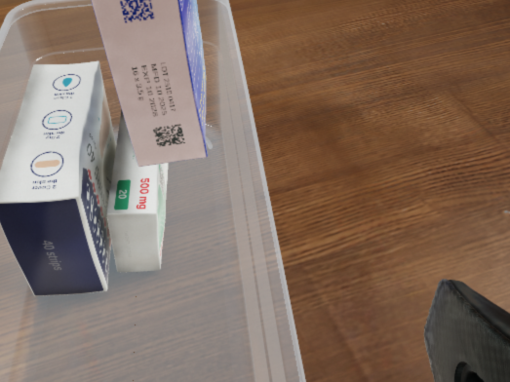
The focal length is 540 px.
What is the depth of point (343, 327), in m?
0.27
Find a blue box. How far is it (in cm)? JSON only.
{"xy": [137, 17], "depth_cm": 18.4}
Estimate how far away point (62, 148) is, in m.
0.26
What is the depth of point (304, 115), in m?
0.39
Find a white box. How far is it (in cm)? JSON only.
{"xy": [43, 181], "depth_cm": 24.2}
